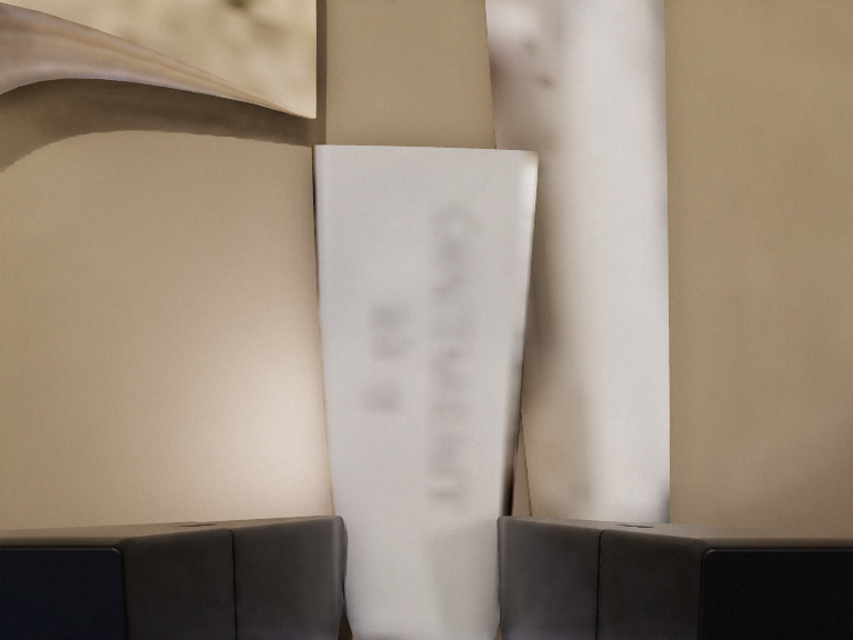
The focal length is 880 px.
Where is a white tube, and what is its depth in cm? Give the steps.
Pixel: (435, 221)
Opposite edges: (322, 392), (521, 392)
Size in the image = 521 − 322 = 199 px
Actual size ≈ 3.0 cm
Depth = focal length × actual size / size in the image = 880 × 3.0 / 199 = 13.3 cm
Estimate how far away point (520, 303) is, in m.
0.137
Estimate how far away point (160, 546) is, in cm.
6.1
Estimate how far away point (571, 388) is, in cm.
13.6
